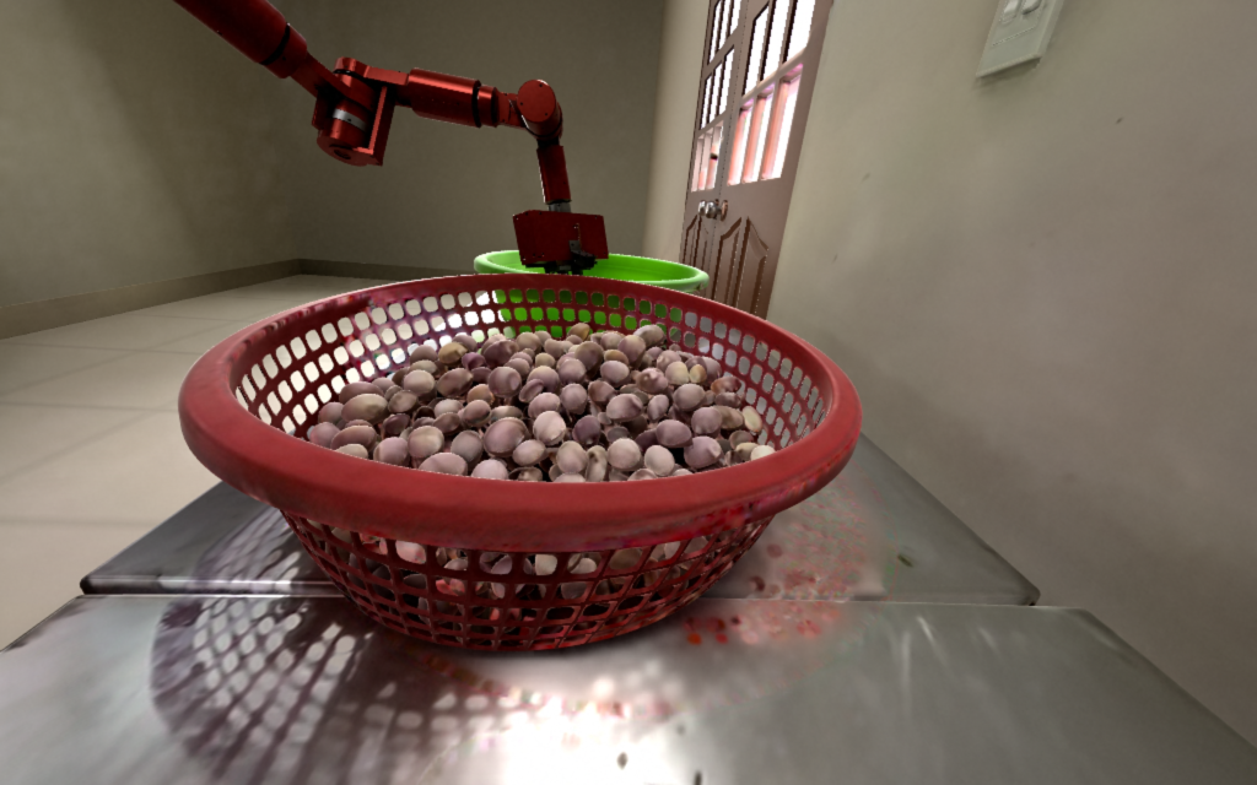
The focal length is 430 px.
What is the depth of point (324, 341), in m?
0.31
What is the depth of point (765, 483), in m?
0.15
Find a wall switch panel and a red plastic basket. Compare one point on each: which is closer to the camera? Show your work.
Wall switch panel: pixel (1019, 43), depth ≈ 40.0 cm
Red plastic basket: pixel (740, 494), depth ≈ 14.8 cm
Depths: 14.8 < 40.0
Closer to the camera: red plastic basket
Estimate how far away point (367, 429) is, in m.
0.26
